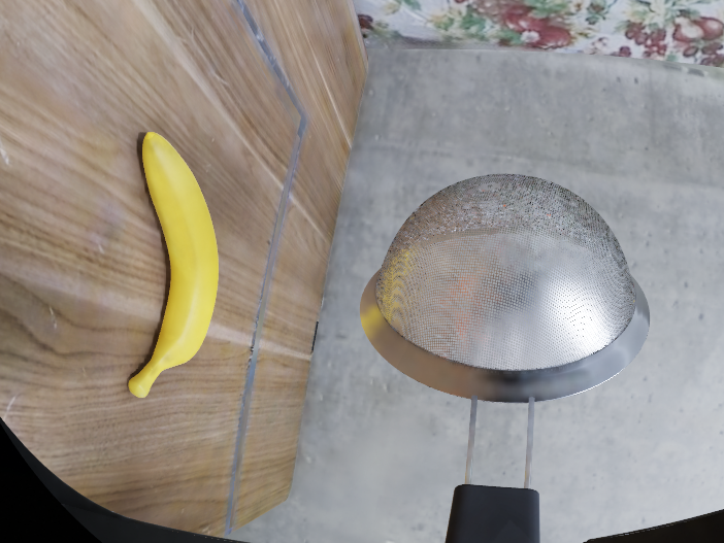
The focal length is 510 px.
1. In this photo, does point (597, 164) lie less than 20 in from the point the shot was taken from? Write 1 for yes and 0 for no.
0
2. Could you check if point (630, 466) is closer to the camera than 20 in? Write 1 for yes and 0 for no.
0
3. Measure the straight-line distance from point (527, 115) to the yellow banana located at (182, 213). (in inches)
25.9 in
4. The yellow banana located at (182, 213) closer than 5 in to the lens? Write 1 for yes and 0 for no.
0
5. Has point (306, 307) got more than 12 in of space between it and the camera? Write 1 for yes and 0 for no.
1
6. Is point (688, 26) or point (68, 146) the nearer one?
point (68, 146)
